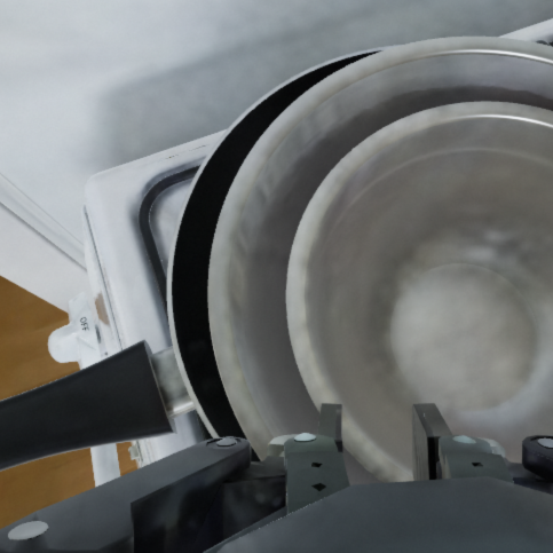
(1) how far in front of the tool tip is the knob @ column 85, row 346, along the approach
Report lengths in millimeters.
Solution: 214 millimeters
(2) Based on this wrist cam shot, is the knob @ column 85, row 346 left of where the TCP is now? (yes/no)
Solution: Yes
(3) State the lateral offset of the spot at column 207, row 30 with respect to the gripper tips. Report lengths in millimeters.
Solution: 107 millimeters left
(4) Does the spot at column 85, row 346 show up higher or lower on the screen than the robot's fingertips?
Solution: Higher
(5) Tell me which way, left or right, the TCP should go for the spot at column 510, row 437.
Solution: Right
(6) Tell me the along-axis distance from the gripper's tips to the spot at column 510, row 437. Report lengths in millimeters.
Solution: 118 millimeters
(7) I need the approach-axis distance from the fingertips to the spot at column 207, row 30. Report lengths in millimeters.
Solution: 245 millimeters
